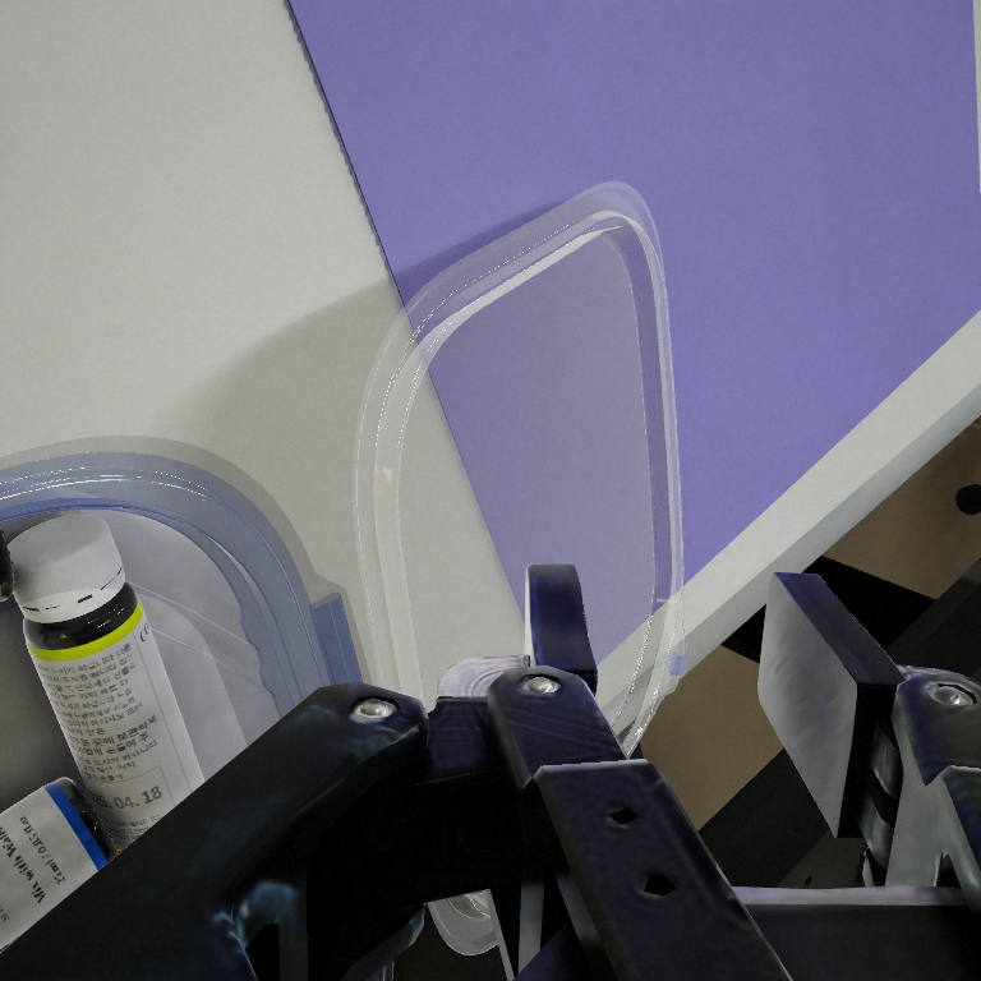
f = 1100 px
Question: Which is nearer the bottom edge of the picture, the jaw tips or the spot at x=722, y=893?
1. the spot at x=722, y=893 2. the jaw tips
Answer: 1.

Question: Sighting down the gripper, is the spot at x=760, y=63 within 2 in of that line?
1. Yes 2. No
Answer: 2.

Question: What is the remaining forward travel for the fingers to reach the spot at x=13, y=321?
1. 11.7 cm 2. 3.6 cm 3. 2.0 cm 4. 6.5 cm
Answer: 4.

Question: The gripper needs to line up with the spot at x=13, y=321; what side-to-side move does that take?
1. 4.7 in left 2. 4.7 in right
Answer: 1.

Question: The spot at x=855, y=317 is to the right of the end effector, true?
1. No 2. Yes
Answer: 2.

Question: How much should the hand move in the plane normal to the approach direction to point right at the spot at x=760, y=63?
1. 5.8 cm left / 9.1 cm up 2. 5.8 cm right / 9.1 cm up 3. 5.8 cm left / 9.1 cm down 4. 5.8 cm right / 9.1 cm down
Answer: 2.

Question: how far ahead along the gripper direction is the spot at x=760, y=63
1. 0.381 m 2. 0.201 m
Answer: 2.

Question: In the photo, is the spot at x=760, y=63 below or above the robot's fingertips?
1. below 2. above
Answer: 2.

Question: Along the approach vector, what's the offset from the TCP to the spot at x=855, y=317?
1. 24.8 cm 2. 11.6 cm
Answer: 1.

